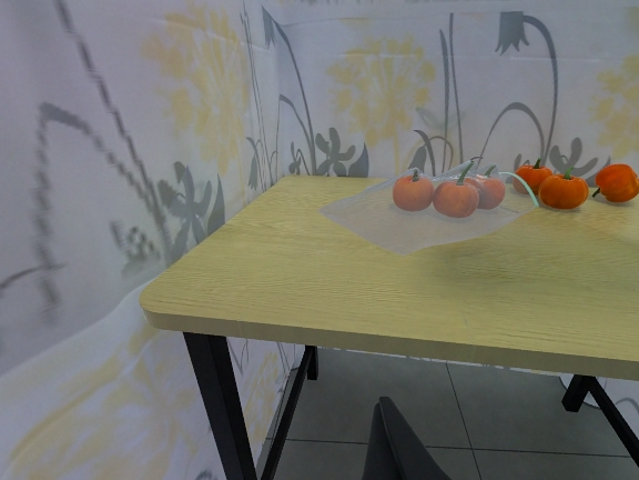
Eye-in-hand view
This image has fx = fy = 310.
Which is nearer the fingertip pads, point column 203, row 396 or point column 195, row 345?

Point column 195, row 345.

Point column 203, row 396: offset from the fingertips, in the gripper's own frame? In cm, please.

Left by 21.8cm, down by 26.4cm, forward by 28.5cm.

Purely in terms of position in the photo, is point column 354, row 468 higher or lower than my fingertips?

Lower.

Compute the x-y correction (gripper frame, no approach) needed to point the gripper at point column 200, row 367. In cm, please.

Left by 21.0cm, down by 20.5cm.

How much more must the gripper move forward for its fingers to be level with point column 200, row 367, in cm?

27.5cm.

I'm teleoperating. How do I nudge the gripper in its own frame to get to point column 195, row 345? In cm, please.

Left by 20.7cm, down by 16.5cm, forward by 26.8cm.

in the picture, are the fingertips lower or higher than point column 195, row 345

Lower.

